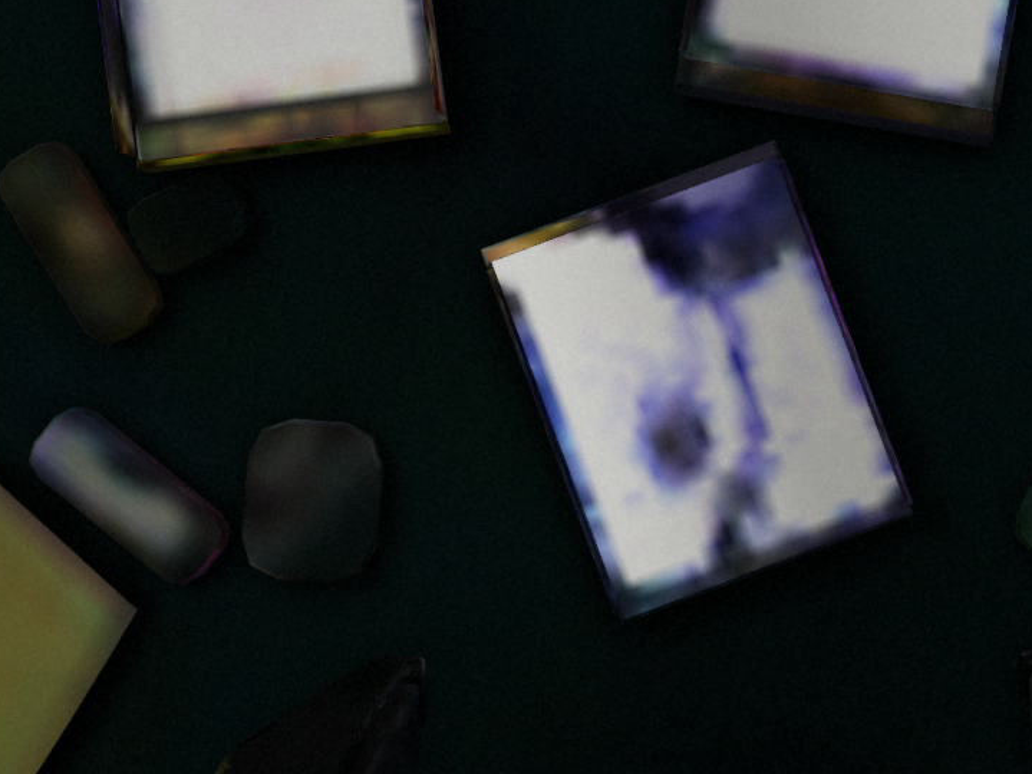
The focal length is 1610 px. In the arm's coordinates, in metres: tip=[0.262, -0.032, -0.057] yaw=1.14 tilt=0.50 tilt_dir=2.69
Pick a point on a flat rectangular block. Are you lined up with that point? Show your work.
Flat rectangular block: pixel (685, 290)
Where the gripper would land: (711, 614)
Offset right in the image ≈ -0.003 m
Offset up in the image ≈ 0.027 m
Image right, in the arm's axes = (cos(yaw), sin(yaw)) = (cos(1.14), sin(1.14)) = (0.418, 0.909)
Image up, in the arm's axes = (-sin(yaw), cos(yaw)) = (-0.909, 0.418)
Move = offset right × image right + offset up × image up = -0.003 × (0.418, 0.909) + 0.027 × (-0.909, 0.418) = (-0.026, 0.009) m
Target = tip + move = (0.262, -0.032) + (-0.026, 0.009) = (0.236, -0.023) m
Distance to move = √((-0.026)² + 0.009²) = 0.028 m
Lined up (within 0.02 m)? 0.028 ≥ 0.02, so no
